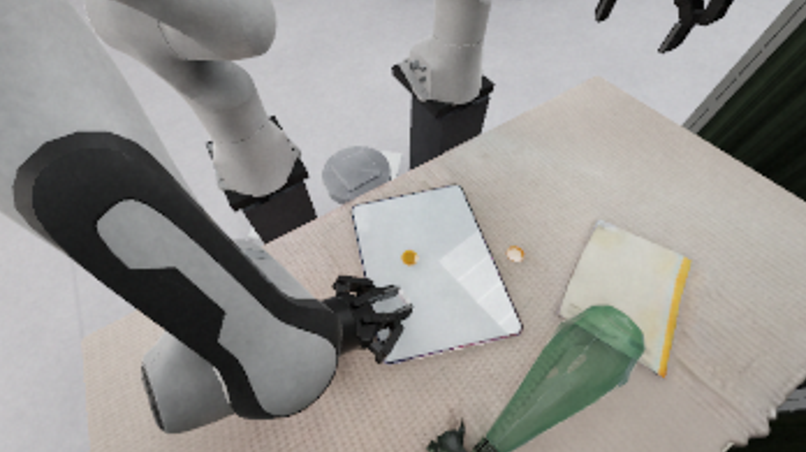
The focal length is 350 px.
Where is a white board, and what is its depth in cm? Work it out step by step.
Pixel: (475, 288)
Edge pixels: (417, 192), (455, 349)
Size in pixels = √((455 − 417)² + (349 − 192)²) = 162 px
Real size ≈ 29.5 cm
Depth = focal length × real size / size in pixels = 350 × 29.5 / 162 = 63.7 cm
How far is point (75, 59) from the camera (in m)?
0.181
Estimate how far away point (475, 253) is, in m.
0.631
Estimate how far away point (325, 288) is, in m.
0.618
